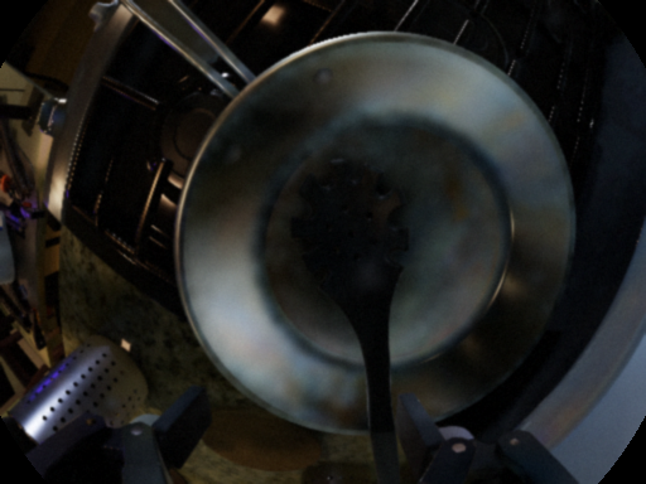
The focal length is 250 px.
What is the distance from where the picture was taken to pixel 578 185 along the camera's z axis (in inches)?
6.55

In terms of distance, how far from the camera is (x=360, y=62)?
0.11 metres

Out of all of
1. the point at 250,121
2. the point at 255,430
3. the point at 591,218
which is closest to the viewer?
the point at 250,121

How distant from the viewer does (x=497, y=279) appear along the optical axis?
0.18 meters

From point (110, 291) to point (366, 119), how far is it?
1.015ft

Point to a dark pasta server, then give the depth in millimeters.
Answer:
[366,298], 140 millimeters

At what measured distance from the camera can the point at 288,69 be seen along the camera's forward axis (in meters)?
0.10

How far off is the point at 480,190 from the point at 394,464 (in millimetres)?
227

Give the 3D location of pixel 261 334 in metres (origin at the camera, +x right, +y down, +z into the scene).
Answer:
(-0.044, 0.067, 0.171)

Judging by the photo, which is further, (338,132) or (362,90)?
(338,132)

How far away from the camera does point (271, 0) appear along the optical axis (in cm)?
13.0

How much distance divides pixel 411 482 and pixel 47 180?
68.7 centimetres

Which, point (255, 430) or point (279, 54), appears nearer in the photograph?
point (279, 54)

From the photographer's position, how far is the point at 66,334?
23.4 cm

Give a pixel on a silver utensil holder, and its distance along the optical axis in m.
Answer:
(85, 357), 0.180 m

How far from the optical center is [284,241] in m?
0.17

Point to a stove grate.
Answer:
(158, 183)

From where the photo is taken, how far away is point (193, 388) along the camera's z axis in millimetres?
89

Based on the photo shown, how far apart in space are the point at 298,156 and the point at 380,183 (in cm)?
5.6

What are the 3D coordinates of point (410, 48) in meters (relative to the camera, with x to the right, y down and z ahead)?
(0.045, -0.100, 0.098)
